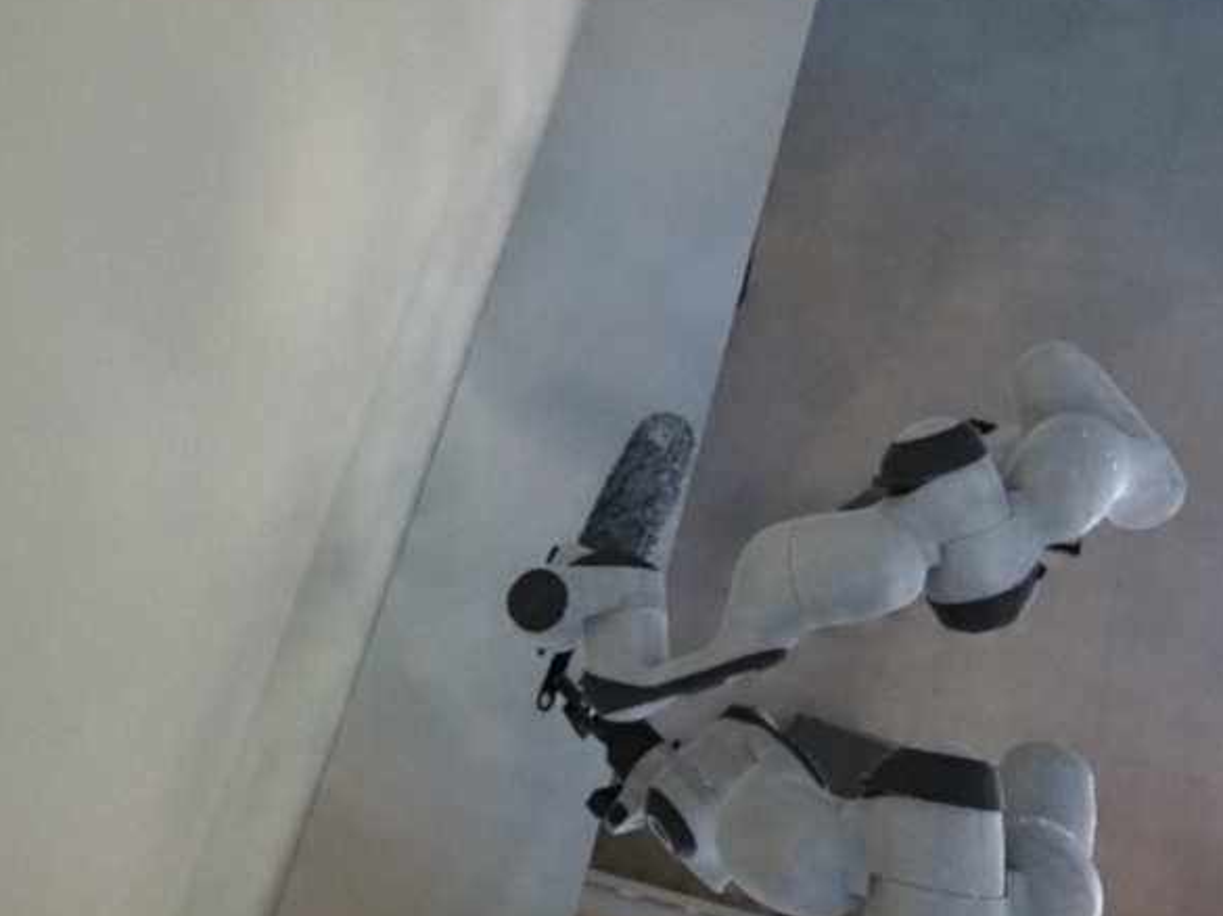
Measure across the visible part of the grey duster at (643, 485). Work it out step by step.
Actual size ≈ 10.2 cm
Endpoints: (612, 472), (677, 501)
Apparent size = √((677 - 612)² + (501 - 472)²) = 71 px
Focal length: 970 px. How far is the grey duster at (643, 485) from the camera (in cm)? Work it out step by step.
Depth = focal length × actual size / apparent size = 970 × 10.2 / 71 = 139.4 cm
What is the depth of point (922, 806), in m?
0.79
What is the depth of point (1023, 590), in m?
0.95
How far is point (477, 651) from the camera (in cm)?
145.5
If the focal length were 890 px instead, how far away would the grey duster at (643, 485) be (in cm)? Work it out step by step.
Depth = focal length × actual size / apparent size = 890 × 10.2 / 71 = 127.9 cm
